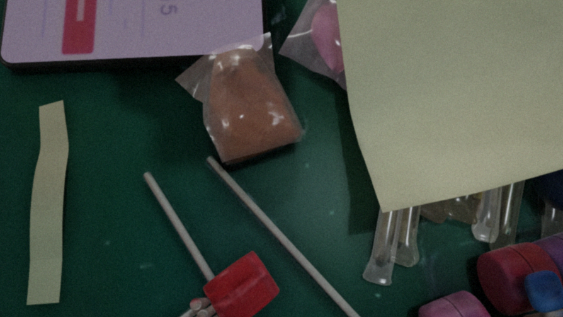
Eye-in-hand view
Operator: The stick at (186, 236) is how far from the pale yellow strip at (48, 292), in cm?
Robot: 7.9cm
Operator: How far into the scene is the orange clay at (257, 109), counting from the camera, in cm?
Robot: 21.7cm
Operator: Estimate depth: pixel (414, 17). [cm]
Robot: 24.1cm
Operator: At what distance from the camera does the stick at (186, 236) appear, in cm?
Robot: 22.1cm
